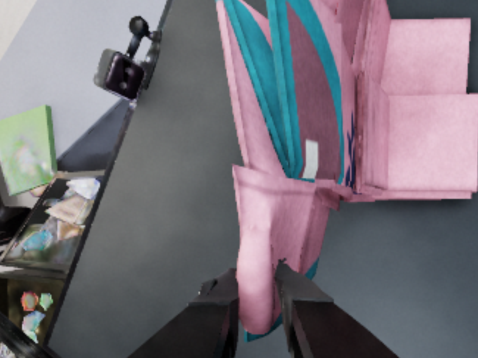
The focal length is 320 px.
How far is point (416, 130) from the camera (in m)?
0.279
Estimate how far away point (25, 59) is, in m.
1.103
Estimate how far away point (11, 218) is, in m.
1.449
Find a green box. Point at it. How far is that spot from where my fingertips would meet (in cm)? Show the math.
Where the fingertips would meet: pixel (258, 270), depth: about 12.6 cm
Green box: pixel (24, 167), depth: about 109.0 cm
Ahead = object depth - fingertip depth = 109.0 - 12.6 = 96.4 cm
Right of the fingertips: about -80.4 cm
Down from the fingertips: about -19.4 cm
Distance = sqrt(ahead^2 + right^2 + down^2) = sqrt(96.4^2 + (-80.4)^2 + (-19.4)^2) = 127.0 cm
